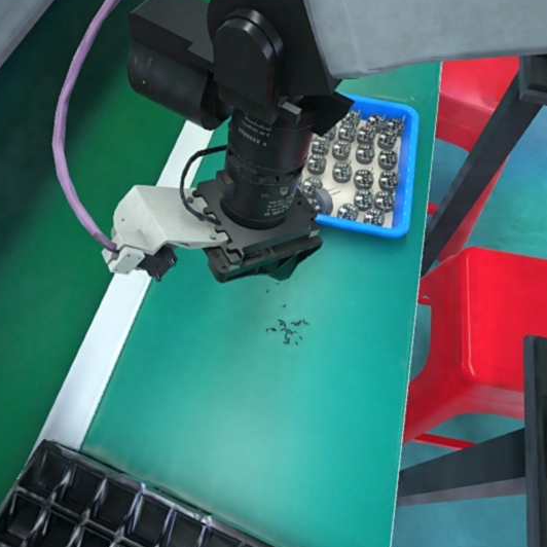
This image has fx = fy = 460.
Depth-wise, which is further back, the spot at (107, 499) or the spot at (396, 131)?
the spot at (396, 131)
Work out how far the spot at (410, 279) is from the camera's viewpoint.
~0.528 m
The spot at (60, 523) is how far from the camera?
~0.384 m
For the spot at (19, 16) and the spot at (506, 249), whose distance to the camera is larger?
the spot at (506, 249)
